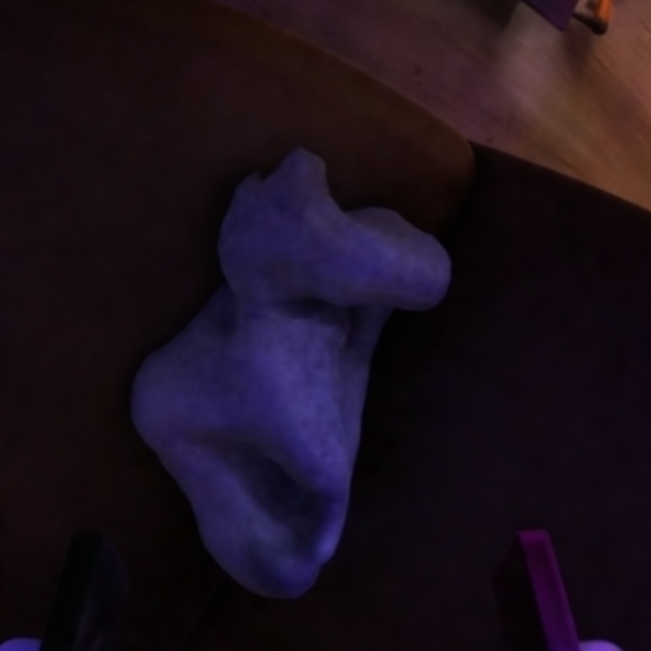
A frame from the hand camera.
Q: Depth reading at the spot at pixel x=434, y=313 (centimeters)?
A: About 24.5 cm.
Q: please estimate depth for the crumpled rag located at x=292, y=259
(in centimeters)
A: About 16.5 cm.
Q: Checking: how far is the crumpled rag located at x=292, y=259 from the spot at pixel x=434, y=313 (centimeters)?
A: About 10.2 cm.
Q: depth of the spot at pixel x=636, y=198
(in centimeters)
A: About 83.0 cm.
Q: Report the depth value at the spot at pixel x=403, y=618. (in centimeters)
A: About 18.6 cm.
